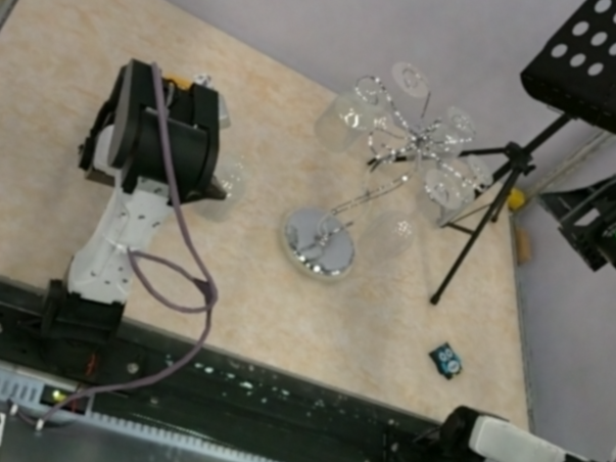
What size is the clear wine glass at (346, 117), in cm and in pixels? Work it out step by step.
Real size ≈ 12.8 cm
Opposite edges: (320, 144), (378, 86)
Apparent size = √((378 − 320)² + (144 − 86)²) = 82 px
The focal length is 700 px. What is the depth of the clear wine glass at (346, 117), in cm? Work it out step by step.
Distance from the camera = focal length × real size ÷ apparent size = 700 × 12.8 ÷ 82 = 109.3 cm
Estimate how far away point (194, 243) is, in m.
1.13
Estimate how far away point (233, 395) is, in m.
1.04
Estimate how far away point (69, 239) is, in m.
1.01
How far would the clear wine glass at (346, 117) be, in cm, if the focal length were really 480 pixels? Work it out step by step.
Distance from the camera = focal length × real size ÷ apparent size = 480 × 12.8 ÷ 82 = 74.9 cm
